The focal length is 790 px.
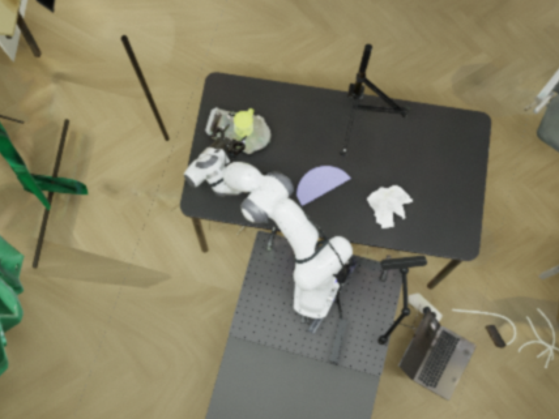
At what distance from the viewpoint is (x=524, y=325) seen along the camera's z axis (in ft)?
13.329

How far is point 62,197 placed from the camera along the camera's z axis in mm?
4211

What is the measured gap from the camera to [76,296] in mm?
4063

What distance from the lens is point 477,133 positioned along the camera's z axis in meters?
3.567

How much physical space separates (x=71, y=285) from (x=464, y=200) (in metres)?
2.032

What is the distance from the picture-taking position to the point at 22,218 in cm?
417.5

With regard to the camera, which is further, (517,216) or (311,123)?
(517,216)

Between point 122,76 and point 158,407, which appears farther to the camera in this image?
point 122,76

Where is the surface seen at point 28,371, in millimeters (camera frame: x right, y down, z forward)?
(-1269, 818, 3952)

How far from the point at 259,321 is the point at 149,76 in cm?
177.9

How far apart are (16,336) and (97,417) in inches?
23.36

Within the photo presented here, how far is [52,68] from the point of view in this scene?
14.514 ft

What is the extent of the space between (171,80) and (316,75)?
81.3 centimetres

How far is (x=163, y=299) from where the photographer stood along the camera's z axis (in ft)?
13.343

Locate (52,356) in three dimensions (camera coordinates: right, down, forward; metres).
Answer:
(-1.149, 0.749, 3.974)

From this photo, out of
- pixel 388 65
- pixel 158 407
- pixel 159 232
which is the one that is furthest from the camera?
pixel 388 65

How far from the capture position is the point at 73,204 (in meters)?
4.202
